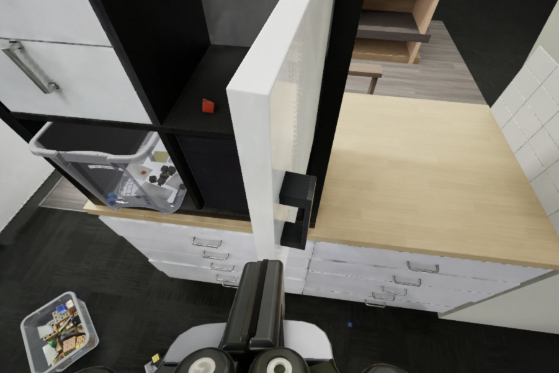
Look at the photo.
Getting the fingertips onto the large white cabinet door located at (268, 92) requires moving 0.2 cm to the right, 6.8 cm up and 1.4 cm forward.
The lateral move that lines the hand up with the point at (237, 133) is 1.2 cm to the left.
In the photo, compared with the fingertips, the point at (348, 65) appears higher.
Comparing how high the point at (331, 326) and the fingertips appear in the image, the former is lower.
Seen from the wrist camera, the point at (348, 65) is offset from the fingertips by 10.3 cm to the right.
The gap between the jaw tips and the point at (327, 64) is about 39.8 cm.
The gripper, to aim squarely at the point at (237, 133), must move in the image up.
